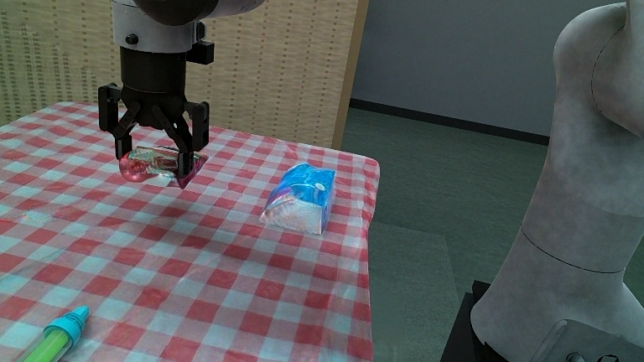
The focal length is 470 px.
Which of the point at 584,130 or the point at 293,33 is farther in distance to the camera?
the point at 293,33

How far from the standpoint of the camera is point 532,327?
19.82 inches

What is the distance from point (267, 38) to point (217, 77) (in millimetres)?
172

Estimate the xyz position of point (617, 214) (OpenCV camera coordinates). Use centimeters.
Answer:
(28.0, 3.2, 44.0)

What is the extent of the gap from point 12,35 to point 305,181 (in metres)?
0.889

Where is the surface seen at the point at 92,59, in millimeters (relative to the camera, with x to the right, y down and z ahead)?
(-581, -309, 1179)

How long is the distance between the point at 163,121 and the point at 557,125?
17.79 inches

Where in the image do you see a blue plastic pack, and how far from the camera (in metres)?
[289, 202], 0.703 metres

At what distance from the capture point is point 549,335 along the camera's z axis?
1.603 ft

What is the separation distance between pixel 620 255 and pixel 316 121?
1.035 m

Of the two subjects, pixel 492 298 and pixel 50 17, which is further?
pixel 50 17

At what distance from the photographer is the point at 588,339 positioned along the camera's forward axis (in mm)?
491

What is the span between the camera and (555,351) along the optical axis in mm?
499

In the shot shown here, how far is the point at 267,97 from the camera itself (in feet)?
4.383

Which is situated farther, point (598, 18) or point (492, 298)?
point (492, 298)

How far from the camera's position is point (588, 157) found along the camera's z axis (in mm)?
465

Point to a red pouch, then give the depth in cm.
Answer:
[160, 166], 61.1 cm

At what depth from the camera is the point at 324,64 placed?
52.70 inches

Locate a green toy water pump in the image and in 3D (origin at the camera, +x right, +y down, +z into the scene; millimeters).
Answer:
[61,328], at (-247, 140, 442)

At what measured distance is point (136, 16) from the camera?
0.501 metres
